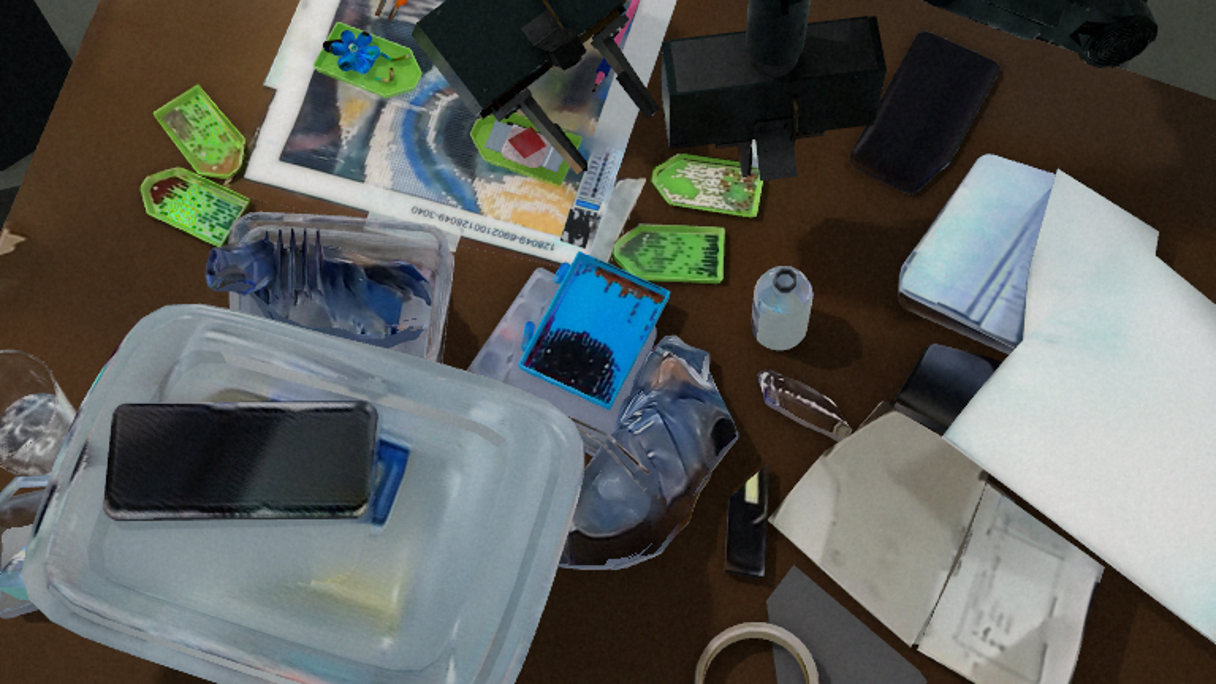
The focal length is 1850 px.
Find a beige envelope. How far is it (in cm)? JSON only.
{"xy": [887, 524], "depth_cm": 143.2}
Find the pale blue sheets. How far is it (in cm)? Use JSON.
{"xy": [987, 303], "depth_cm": 148.2}
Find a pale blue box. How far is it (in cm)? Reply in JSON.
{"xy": [944, 262], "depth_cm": 149.8}
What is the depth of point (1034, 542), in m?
1.407
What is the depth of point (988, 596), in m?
1.400
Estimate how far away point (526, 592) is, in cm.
123.7
